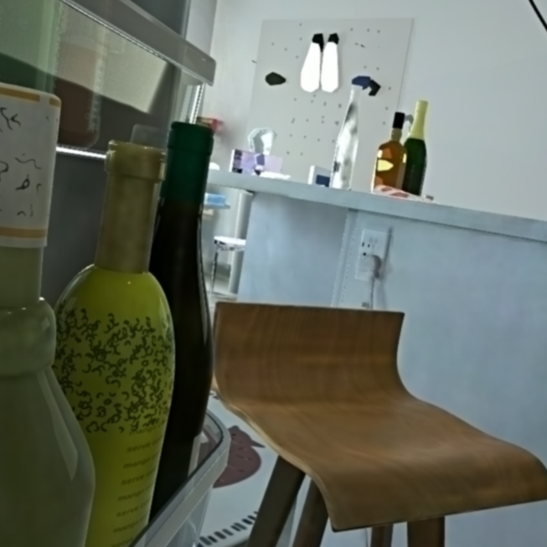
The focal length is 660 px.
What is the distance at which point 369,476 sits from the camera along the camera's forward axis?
2.344ft

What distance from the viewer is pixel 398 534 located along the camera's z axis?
1.390m

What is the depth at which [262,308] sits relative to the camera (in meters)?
0.986

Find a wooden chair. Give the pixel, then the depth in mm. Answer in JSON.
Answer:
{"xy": [341, 399], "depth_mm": 1014}

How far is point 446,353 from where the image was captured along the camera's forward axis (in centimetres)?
132.5

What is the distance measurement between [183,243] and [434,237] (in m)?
1.016

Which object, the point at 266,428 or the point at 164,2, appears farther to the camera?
the point at 266,428

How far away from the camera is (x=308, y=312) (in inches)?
40.40

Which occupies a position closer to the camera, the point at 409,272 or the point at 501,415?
the point at 501,415

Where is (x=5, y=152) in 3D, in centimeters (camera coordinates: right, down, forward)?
(-8.9, -4.0, 22.3)

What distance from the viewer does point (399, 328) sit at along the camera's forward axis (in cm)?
111.7

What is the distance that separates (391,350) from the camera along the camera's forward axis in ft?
3.663

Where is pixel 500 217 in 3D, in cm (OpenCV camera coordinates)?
(43.4, -10.7, 123.5)

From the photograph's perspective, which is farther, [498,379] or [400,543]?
[400,543]

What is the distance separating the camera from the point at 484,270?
127.6 centimetres

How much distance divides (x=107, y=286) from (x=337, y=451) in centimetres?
52.9

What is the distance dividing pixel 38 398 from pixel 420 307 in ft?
3.899

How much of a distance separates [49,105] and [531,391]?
1175 mm
